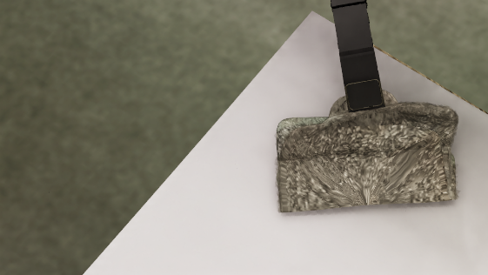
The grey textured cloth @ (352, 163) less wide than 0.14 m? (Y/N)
Y
